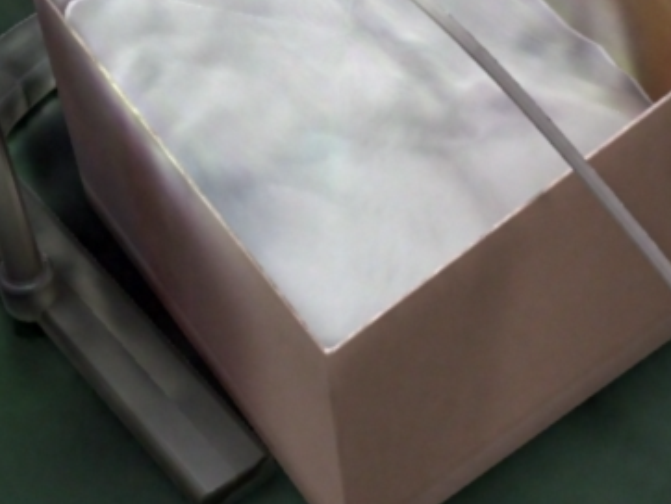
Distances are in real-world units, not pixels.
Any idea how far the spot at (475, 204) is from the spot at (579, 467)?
197 mm
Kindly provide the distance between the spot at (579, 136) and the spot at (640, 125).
76 mm
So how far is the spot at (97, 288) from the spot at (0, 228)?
87 mm
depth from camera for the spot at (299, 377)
973 mm
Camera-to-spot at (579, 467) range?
1093 mm
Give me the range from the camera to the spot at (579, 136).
1039 mm
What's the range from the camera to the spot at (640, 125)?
967 mm
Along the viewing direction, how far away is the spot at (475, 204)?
1001 mm
